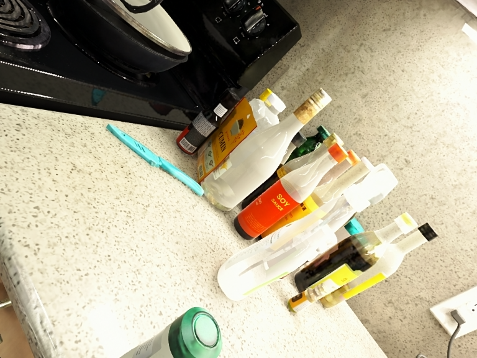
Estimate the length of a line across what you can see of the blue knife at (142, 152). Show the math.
True size ~ 20.0 cm
Endpoints: (106, 127), (202, 193)
Size in pixels = sqrt((202 - 106)**2 + (193 - 127)**2) = 116 px
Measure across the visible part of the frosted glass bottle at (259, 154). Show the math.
True size ~ 26.1 cm
Endpoints: (211, 203), (314, 101)
Size in pixels = sqrt((314 - 211)**2 + (203 - 101)**2) = 145 px
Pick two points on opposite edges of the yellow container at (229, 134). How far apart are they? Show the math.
True size ~ 16.8 cm
Endpoints: (197, 171), (252, 109)
Size in pixels = sqrt((252 - 197)**2 + (171 - 109)**2) = 83 px
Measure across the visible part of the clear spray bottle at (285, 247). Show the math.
True size ~ 27.3 cm
Endpoints: (221, 288), (396, 179)
Size in pixels = sqrt((396 - 221)**2 + (288 - 179)**2) = 206 px
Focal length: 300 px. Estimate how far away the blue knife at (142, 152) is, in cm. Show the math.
Depth = focal length * true size / size in pixels = 300 * 20.0 / 116 = 51.7 cm
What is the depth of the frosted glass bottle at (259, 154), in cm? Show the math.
Depth = focal length * true size / size in pixels = 300 * 26.1 / 145 = 54.0 cm
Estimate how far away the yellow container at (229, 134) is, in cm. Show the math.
Depth = focal length * true size / size in pixels = 300 * 16.8 / 83 = 60.7 cm
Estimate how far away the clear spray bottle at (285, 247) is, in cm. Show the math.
Depth = focal length * true size / size in pixels = 300 * 27.3 / 206 = 39.8 cm
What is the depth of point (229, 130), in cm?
60.7
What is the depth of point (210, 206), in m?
0.57
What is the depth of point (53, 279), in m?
0.28
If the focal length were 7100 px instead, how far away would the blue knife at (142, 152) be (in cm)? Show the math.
Depth = focal length * true size / size in pixels = 7100 * 20.0 / 116 = 1224.1 cm
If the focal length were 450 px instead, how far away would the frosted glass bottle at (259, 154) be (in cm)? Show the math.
Depth = focal length * true size / size in pixels = 450 * 26.1 / 145 = 81.0 cm
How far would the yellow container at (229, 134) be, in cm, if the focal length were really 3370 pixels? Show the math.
Depth = focal length * true size / size in pixels = 3370 * 16.8 / 83 = 682.1 cm
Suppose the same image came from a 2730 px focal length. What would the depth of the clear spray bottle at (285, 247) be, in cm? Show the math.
Depth = focal length * true size / size in pixels = 2730 * 27.3 / 206 = 361.8 cm
